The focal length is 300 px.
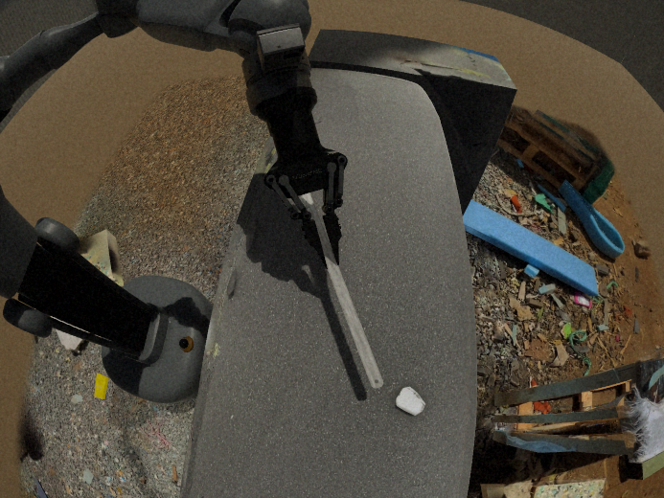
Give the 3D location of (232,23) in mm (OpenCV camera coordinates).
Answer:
(-111, -249, 248)

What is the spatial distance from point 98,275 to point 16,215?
345 millimetres

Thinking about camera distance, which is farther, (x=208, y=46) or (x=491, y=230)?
(x=491, y=230)

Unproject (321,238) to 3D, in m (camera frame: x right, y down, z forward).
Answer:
(-0.013, -0.012, 0.360)

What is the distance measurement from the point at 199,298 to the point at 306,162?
40.89 inches

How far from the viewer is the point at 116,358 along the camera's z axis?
0.98 m

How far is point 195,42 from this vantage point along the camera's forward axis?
0.948ft

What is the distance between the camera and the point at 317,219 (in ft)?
1.23

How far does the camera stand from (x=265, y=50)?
0.680ft

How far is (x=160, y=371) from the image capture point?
96.2 cm

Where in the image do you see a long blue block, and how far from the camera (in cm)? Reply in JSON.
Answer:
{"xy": [493, 229], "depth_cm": 152.0}

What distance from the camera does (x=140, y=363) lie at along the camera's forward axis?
966 mm

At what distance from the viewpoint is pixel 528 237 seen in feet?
4.90

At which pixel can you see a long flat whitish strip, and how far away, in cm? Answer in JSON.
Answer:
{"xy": [354, 320], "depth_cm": 31.2}

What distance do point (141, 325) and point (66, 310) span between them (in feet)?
1.39

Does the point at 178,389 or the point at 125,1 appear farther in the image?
the point at 178,389

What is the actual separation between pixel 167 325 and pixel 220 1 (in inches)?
44.09

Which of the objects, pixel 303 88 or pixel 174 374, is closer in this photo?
pixel 303 88

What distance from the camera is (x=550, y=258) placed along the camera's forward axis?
1423 millimetres
